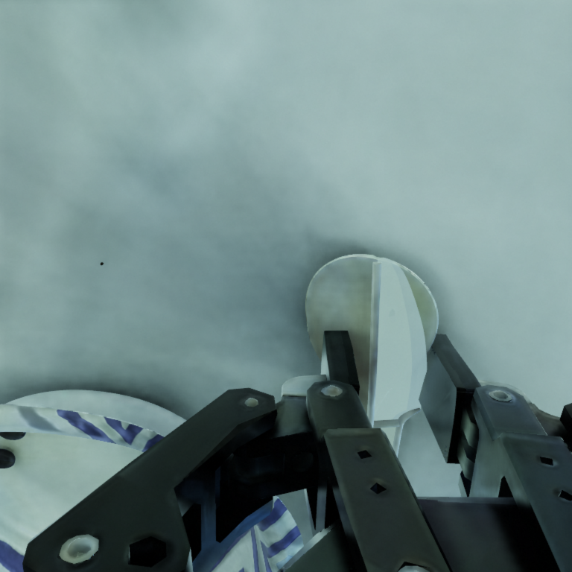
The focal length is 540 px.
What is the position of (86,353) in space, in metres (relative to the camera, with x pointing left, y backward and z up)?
(0.066, -0.176, -0.022)

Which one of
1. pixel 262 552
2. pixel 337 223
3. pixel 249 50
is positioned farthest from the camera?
pixel 262 552

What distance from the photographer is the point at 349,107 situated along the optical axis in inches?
5.24

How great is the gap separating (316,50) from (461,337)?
0.321 ft

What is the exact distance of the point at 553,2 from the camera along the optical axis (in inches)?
4.73

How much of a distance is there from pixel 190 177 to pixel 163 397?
8.2 cm

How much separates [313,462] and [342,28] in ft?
0.33

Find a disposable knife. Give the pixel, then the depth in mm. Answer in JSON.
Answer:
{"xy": [405, 346], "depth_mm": 152}

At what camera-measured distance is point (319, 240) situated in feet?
0.50

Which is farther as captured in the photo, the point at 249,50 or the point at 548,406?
the point at 548,406

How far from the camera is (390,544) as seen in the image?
0.07m

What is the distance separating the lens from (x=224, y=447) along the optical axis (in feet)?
0.34

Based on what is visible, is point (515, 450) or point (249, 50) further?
point (249, 50)

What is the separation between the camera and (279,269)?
0.520 feet

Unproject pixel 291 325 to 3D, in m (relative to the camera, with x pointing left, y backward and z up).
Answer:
(-0.002, -0.169, -0.012)

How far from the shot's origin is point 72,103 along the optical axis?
0.13 m

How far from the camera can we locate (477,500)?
0.09 metres

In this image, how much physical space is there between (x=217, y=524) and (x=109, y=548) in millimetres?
39
